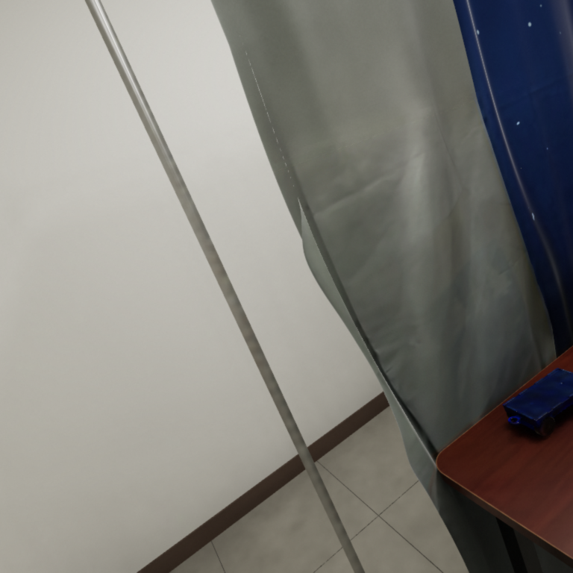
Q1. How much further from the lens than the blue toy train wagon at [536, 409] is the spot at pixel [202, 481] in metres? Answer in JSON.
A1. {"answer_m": 1.09}

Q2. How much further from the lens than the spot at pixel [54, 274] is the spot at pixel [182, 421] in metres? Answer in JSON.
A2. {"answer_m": 0.24}

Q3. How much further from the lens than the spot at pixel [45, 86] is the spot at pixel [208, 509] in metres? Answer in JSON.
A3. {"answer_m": 0.37}

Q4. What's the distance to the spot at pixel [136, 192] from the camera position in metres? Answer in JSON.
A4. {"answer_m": 1.65}

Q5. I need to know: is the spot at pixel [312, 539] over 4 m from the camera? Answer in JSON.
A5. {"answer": false}

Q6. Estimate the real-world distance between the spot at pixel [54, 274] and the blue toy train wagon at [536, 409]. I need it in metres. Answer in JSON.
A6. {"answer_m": 1.56}

